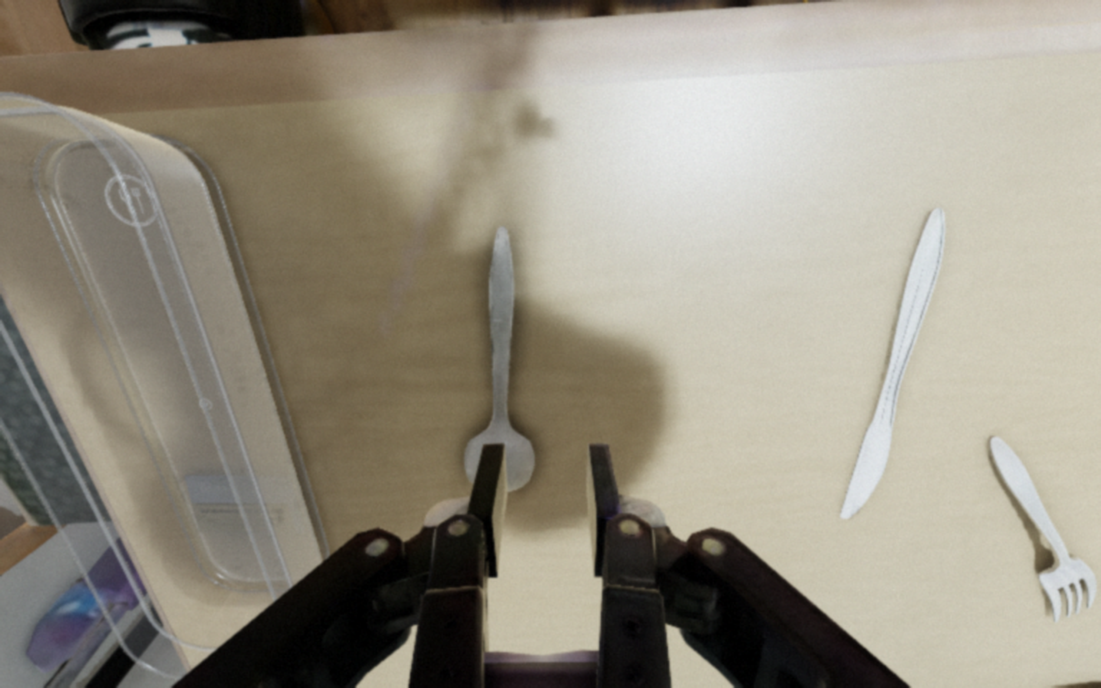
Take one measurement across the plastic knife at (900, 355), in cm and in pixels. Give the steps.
True size ~ 15.8 cm
Edge pixels: (857, 514), (941, 209)
Size in the image = sqrt((941 - 857)**2 + (514 - 209)**2) = 316 px
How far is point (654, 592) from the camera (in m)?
0.090
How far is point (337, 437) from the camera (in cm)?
23.6
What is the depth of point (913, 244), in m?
0.202
